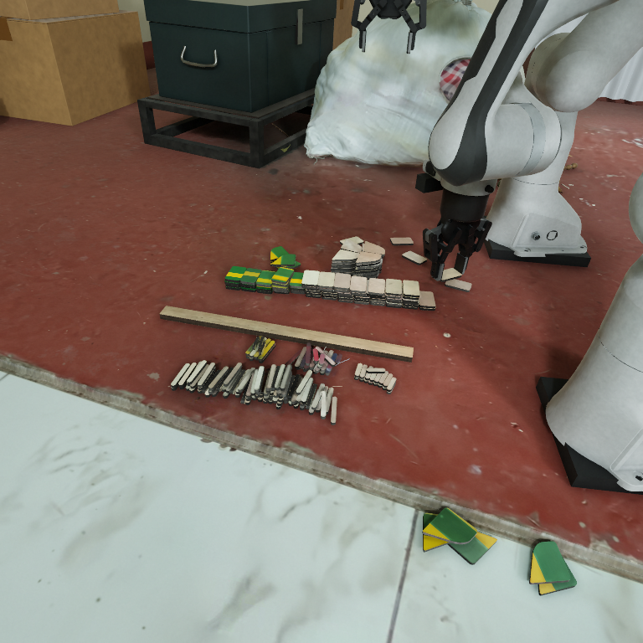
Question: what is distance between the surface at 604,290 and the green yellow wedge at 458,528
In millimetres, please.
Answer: 654 mm

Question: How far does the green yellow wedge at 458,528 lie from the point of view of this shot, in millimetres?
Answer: 533 mm

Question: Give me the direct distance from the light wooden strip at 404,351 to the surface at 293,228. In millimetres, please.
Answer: 473 mm

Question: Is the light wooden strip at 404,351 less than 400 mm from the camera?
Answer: no

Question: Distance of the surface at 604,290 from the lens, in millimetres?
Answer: 956 mm

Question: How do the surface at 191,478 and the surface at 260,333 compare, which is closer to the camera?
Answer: the surface at 191,478

